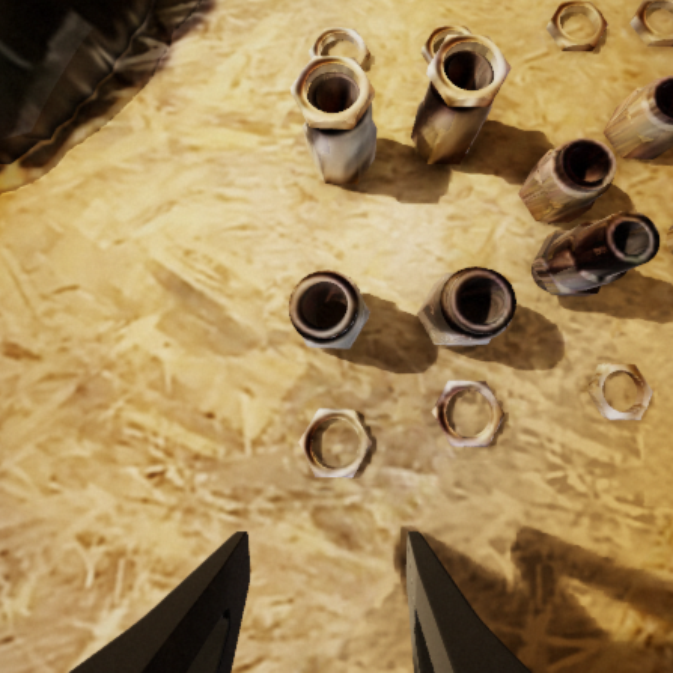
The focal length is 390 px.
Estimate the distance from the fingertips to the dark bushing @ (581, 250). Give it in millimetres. 120 millimetres.
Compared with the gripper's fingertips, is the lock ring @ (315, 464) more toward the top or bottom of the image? Top.
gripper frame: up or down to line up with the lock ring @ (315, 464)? Down.
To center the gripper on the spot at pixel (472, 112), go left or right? Right.
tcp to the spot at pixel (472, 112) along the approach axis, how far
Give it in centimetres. 7.0 centimetres.
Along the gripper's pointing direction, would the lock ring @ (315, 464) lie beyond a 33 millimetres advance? Yes.
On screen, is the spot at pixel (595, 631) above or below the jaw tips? Below.
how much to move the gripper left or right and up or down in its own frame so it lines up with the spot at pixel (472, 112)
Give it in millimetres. Right 49 millimetres / up 119 millimetres.
